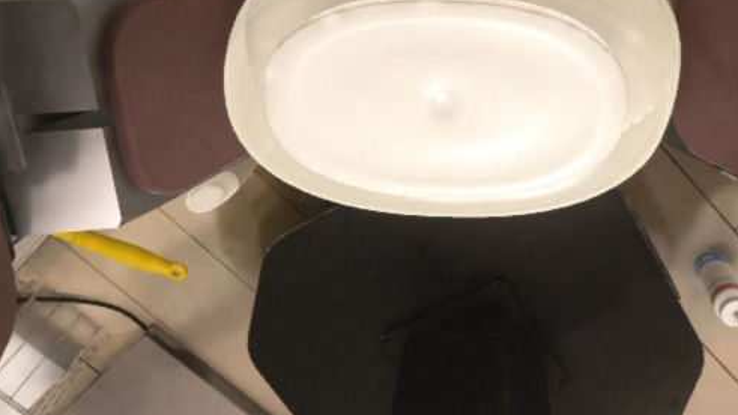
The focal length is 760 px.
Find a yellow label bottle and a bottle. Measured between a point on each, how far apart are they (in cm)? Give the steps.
Yellow label bottle: at (448, 27), depth ≈ 9.2 cm
Bottle: at (719, 269), depth ≈ 114.1 cm
Offset in the image plane ≈ 40.8 cm
Depth offset = 114.1 - 9.2 = 104.9 cm
Straight-line distance = sqrt(offset in the image plane^2 + depth offset^2) = sqrt(40.8^2 + 104.9^2) = 112.6 cm
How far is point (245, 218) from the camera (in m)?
1.198
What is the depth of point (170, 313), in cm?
126.4
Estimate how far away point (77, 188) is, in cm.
10.7
